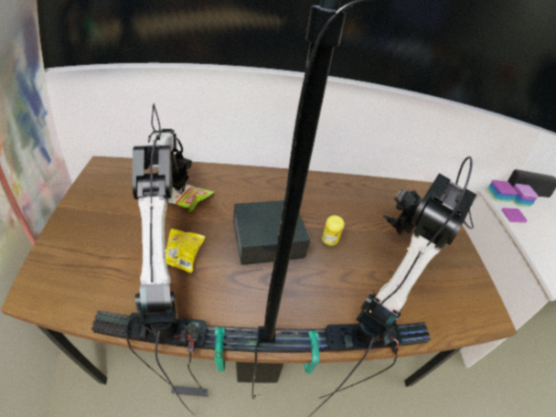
the yellow cylindrical candy bottle @ (328, 235) depth (from camera): 972 millimetres
lens-to-yellow snack bag @ (182, 249) distance: 876 millimetres
the point at (421, 209) distance from lens: 530 millimetres
closer to camera (the point at (17, 42) vs the point at (310, 122)): The point at (310, 122)
depth at the point at (18, 87): 864 millimetres
lens-to-point at (249, 193) distance: 1165 millimetres
distance between the yellow snack bag @ (182, 249) and the yellow cylindrical candy bottle @ (328, 235): 450 millimetres
greater camera distance (the point at (309, 368), the point at (63, 95)): The point at (63, 95)
